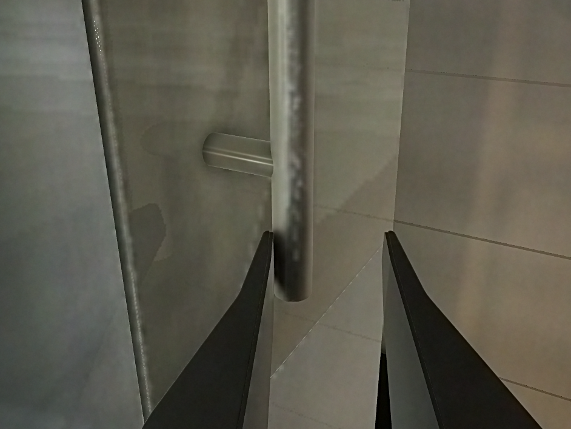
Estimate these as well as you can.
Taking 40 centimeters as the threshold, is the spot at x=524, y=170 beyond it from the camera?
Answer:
yes
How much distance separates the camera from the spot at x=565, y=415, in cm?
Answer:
around 72.2 centimeters
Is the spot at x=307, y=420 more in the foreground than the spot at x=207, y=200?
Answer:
no
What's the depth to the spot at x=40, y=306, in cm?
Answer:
around 13.0 centimeters
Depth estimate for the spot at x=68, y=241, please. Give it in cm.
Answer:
around 13.4 centimeters
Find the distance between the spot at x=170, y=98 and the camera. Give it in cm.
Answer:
around 15.2 centimeters
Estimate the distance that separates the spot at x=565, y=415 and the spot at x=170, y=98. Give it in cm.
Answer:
around 75.1 centimeters
